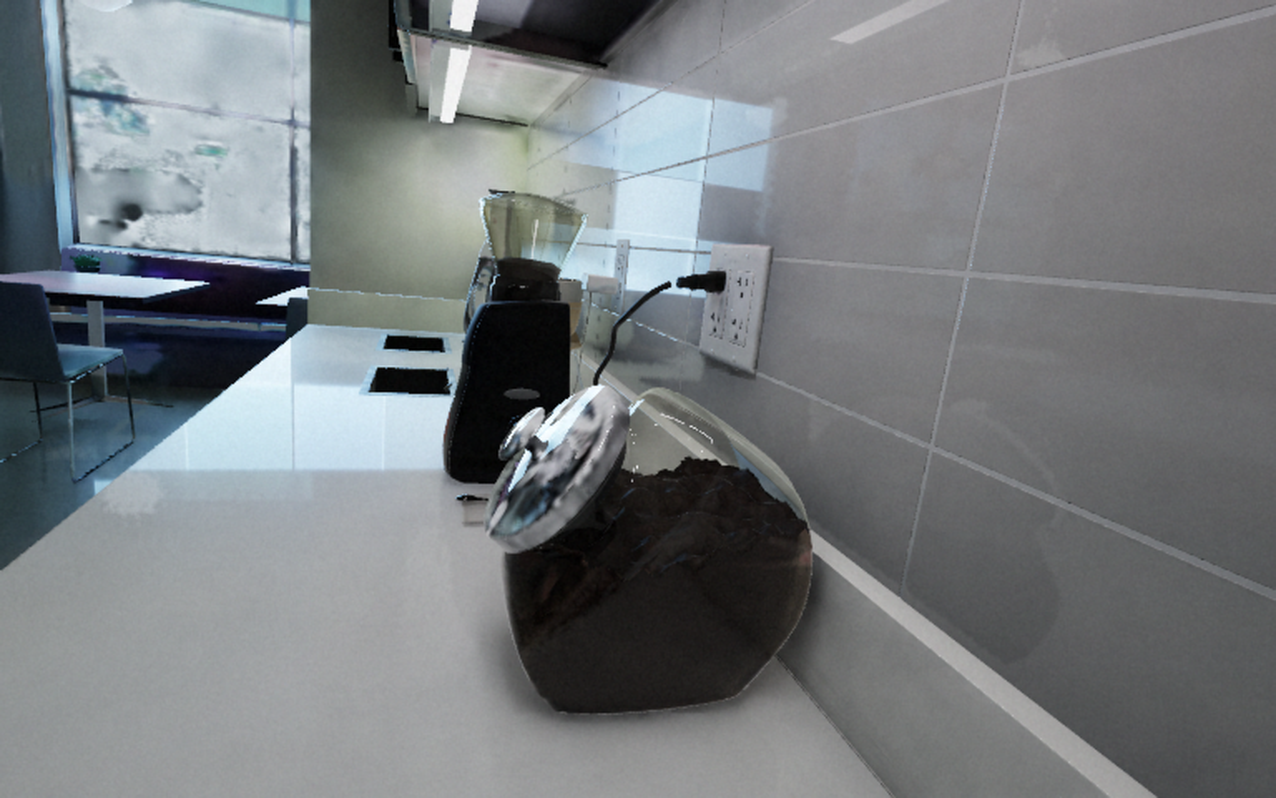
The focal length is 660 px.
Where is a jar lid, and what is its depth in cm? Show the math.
Location: (559, 458)
Endpoints: (486, 535), (614, 392)
Apparent size = √((614 − 486)² + (535 − 392)²) = 192 px
True size ≈ 12.7 cm
Depth = focal length × true size / apparent size = 660 × 12.7 / 192 = 43.7 cm
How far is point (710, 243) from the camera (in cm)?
71.1
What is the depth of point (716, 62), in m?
0.709
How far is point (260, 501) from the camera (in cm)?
70.8
